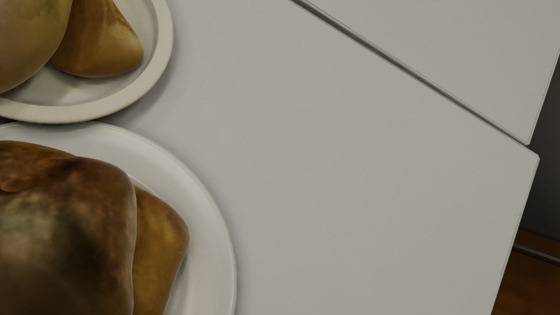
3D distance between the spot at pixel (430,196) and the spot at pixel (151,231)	8 inches
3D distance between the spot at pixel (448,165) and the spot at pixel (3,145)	12 inches
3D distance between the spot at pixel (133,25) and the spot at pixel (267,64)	4 inches
